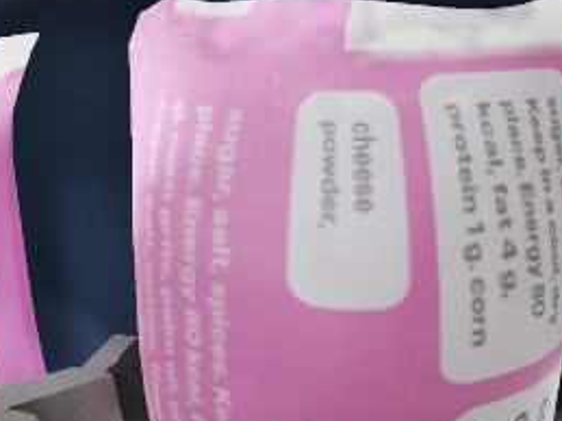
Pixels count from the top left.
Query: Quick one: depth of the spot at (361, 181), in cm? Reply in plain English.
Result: The camera is 5.7 centimetres from the spot at (361, 181).
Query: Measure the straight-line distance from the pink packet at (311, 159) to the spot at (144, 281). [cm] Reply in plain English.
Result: About 3.0 centimetres.
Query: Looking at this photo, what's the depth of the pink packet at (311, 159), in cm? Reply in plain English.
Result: Maybe 6.0 centimetres.
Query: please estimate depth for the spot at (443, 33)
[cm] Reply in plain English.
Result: Its depth is about 6.4 centimetres.
